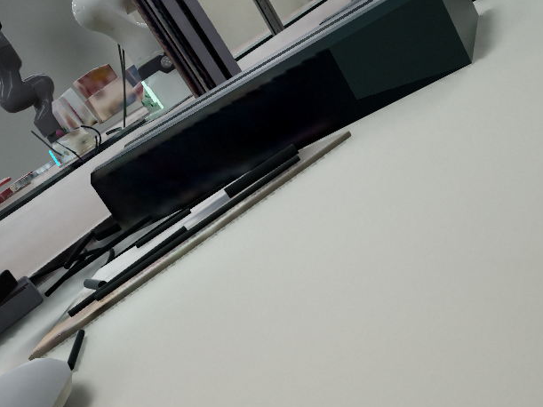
Estimate the distance from the camera to point 127,270. No need to be exact.
Answer: It's 30 cm away.
Please tell me the depth of point 191,164 as seen from the camera. No need to be exact.
Answer: Maybe 37 cm.
I'd like to know how much farther point 147,105 is than point 21,235 from where the camera is. No need to be exact.
Answer: Roughly 81 cm farther from the camera.
Relative to the camera, is point 163,243 nearer than point 139,193?
Answer: yes
